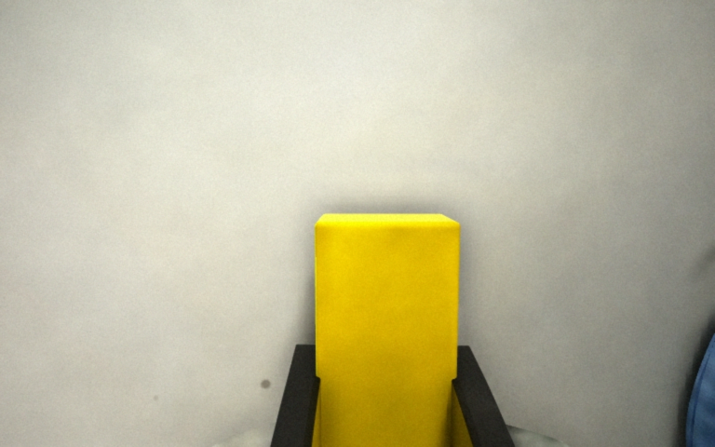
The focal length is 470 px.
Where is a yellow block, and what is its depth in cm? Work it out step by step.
Position in the image: (367, 378)
Edge pixels: (315, 330), (457, 330)
Apparent size = 457 - 315 = 142 px
Real size ≈ 2.7 cm
Distance = focal length × real size / apparent size = 470 × 2.7 / 142 = 8.9 cm
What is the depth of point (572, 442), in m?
0.126
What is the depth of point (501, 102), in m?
0.114
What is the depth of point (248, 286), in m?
0.121
